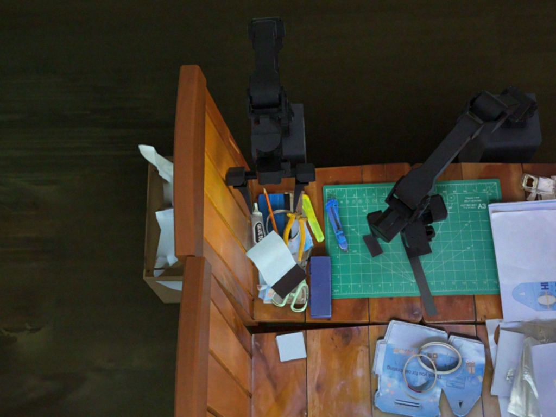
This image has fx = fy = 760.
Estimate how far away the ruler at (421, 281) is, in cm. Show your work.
True size ≈ 15.0 cm
Endpoints: (413, 257), (432, 315)
Size in the image = sqrt((432 - 413)^2 + (315 - 257)^2) = 61 px
Distance = focal length * true size / size in the image = 760 * 15.0 / 61 = 186.9 cm
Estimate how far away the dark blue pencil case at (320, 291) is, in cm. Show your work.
True size ≈ 15.4 cm
Endpoints: (320, 256), (320, 318)
Size in the image = 318 - 256 = 62 px
Distance = focal length * true size / size in the image = 760 * 15.4 / 62 = 188.8 cm
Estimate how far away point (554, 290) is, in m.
1.831
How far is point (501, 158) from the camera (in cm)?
208.9
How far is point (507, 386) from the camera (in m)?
1.764
